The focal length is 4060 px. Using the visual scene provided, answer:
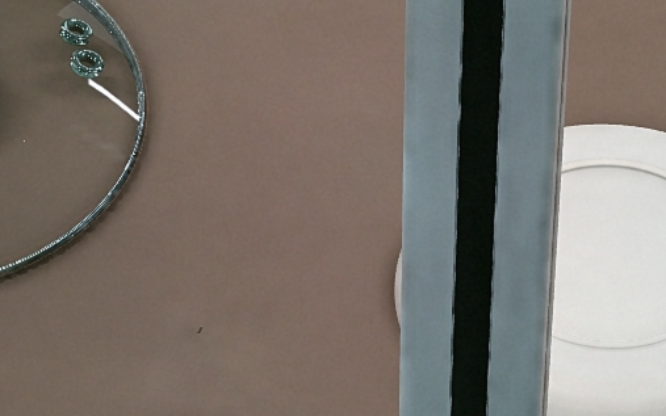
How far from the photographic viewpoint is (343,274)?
189.8cm

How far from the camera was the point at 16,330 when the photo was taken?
187.8cm

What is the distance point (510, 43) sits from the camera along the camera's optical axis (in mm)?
1020

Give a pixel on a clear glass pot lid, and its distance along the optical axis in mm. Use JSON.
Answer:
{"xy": [9, 45], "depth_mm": 1957}

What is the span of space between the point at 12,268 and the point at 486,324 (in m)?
0.815

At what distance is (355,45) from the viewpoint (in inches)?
78.59

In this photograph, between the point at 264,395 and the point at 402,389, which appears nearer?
the point at 402,389

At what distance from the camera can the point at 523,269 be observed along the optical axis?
1.085m

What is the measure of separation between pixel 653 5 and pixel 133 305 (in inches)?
12.45

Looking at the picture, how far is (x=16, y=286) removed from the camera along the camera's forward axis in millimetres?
1895

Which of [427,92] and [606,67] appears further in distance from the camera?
[606,67]

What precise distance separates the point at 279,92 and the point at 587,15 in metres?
0.161

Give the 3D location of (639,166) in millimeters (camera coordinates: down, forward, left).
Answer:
(-20, 1901, -143)

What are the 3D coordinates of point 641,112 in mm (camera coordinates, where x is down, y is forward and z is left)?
(-46, 1965, -149)

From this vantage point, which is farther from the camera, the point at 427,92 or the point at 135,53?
the point at 135,53

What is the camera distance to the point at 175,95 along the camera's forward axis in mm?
1975

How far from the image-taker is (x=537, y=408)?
113.0 cm

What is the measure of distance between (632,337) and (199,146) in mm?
248
